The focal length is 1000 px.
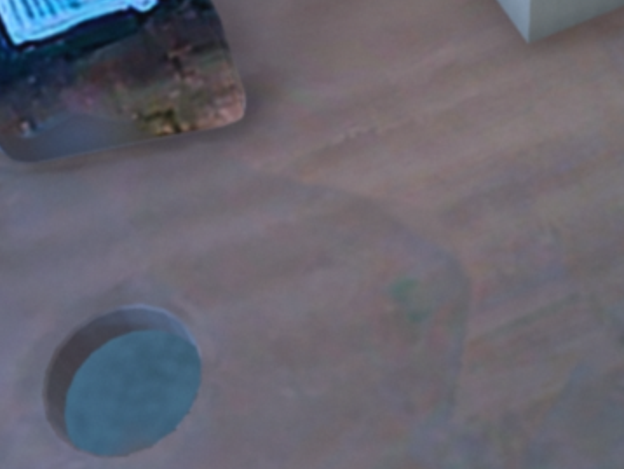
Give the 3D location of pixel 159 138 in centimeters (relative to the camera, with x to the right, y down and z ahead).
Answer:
(-5.2, -3.3, 34.0)

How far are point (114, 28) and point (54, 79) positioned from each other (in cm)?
2.4

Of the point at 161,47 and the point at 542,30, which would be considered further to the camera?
the point at 542,30

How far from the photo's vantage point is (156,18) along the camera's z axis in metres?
0.303

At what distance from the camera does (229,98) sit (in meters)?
0.327

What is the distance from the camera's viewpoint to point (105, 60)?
11.96 inches

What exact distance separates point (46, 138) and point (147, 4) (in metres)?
0.059

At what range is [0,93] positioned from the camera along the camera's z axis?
1.014 feet

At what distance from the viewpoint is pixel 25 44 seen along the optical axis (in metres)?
0.306

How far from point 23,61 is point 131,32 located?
35mm

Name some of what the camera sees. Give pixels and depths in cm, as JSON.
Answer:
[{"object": "small dark case", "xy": [98, 37], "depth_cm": 30.3}]

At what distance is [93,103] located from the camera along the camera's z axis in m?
0.318

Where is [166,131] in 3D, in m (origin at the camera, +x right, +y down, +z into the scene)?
(-0.049, -0.034, 0.334)

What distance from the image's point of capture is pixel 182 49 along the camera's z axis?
11.95 inches

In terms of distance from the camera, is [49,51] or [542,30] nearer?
[49,51]

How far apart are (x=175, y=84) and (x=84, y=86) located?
28 mm

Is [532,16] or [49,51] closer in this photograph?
[49,51]

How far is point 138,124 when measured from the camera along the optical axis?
330 mm
